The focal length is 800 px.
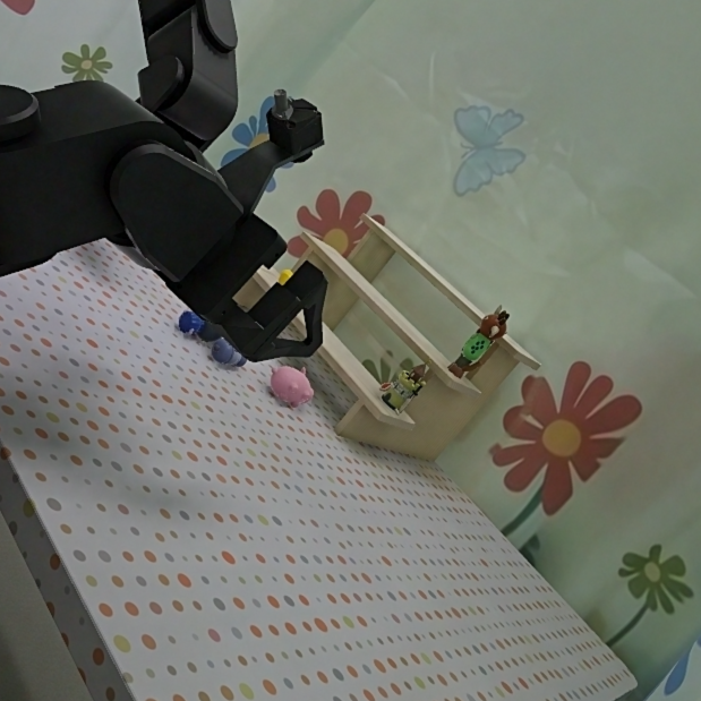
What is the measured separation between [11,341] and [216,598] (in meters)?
0.221

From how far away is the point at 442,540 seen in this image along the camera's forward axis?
749 millimetres

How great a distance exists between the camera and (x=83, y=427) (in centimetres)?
49.3

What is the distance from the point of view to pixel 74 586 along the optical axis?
1.231ft

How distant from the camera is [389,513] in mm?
716

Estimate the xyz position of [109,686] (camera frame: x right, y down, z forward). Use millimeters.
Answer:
(-105, 147, 351)

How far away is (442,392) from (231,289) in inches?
17.71

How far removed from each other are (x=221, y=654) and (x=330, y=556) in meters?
0.174

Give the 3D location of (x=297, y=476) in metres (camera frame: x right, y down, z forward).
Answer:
(-0.043, 0.102, 0.649)

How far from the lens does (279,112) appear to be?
471mm

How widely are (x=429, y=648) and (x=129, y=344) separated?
325 millimetres

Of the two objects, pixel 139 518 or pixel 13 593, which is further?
pixel 13 593

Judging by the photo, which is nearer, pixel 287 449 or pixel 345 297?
pixel 287 449

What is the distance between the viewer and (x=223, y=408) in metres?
0.664

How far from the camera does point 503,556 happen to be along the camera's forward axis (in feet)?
2.725

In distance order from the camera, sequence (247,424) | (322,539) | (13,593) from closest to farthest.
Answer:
1. (322,539)
2. (247,424)
3. (13,593)

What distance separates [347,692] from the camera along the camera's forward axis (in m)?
0.448
